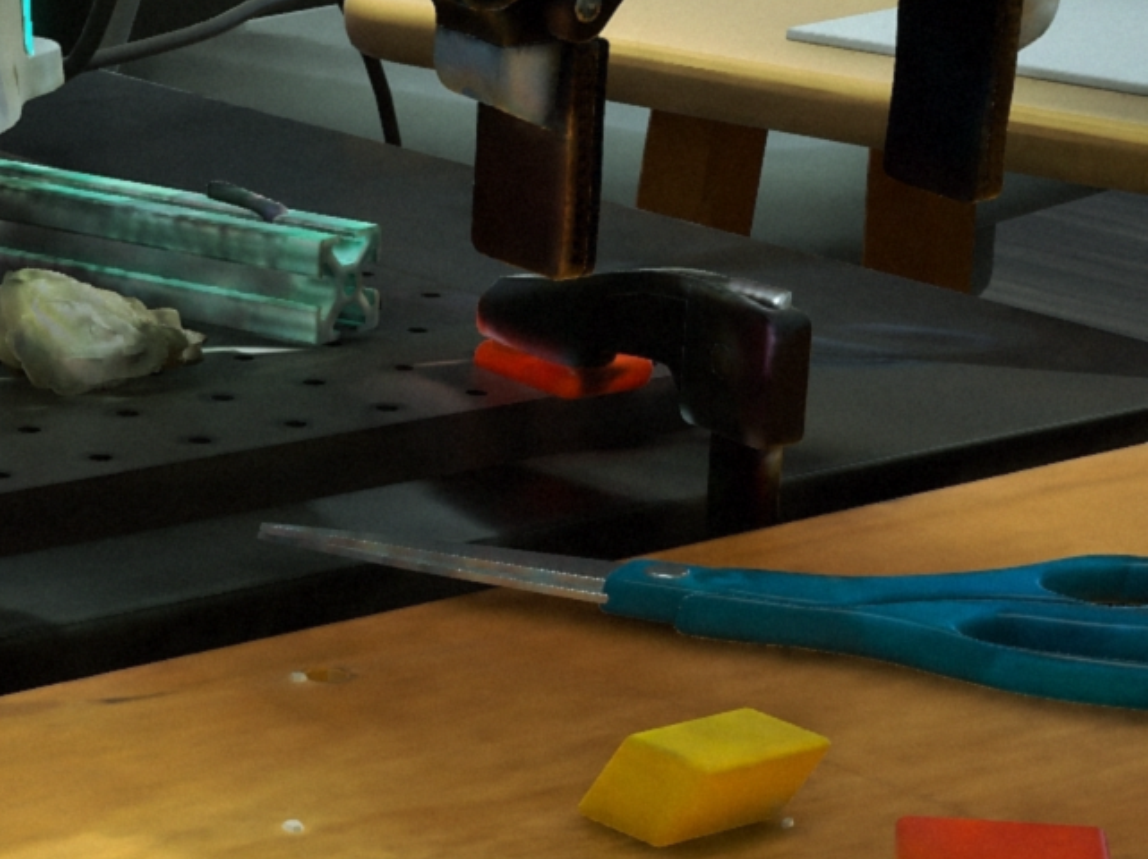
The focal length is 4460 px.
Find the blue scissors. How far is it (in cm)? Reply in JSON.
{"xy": [921, 616], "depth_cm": 83.4}
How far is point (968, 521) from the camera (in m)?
0.93
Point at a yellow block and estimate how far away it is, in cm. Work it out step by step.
Position in the image: (760, 765)
Opposite edges: (578, 807), (829, 745)
Span in the image = sqrt((829 - 578)^2 + (807 - 745)^2) = 259 px
True span ≈ 4.3 cm
Depth = focal length * true span / span in the image = 4460 * 4.3 / 259 = 74.0 cm
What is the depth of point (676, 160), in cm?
141.9
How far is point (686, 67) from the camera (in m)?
1.31
